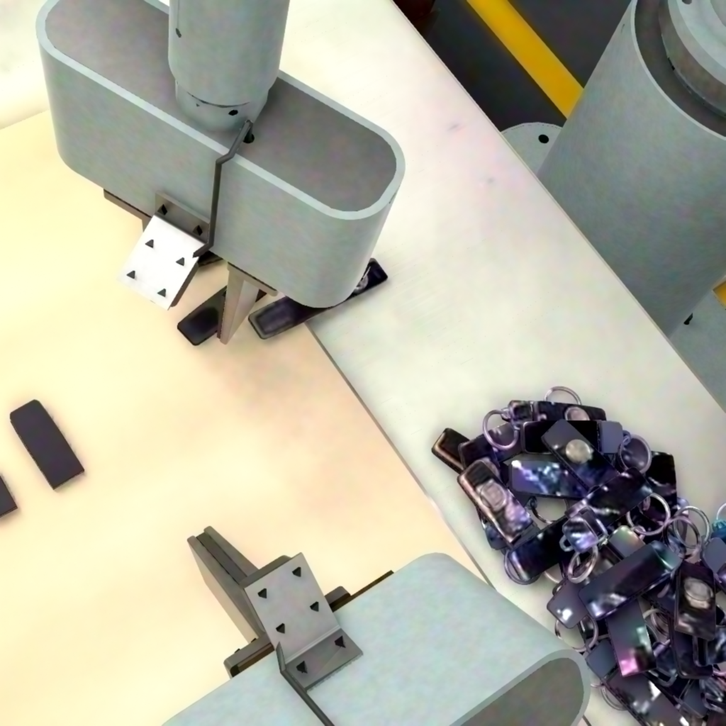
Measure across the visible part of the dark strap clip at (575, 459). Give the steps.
True size ≈ 2.0 cm
Opposite edges: (566, 469), (591, 444)
Apparent size = sqrt((591 - 566)^2 + (469 - 444)^2) = 35 px
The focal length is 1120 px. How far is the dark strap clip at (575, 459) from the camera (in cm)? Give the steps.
Depth = focal length * true size / apparent size = 1120 * 2.0 / 35 = 64.0 cm
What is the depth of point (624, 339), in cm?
70.3
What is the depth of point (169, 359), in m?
0.642
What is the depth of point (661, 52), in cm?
69.2
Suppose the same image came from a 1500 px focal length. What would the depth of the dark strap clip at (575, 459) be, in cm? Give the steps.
Depth = focal length * true size / apparent size = 1500 * 2.0 / 35 = 85.7 cm
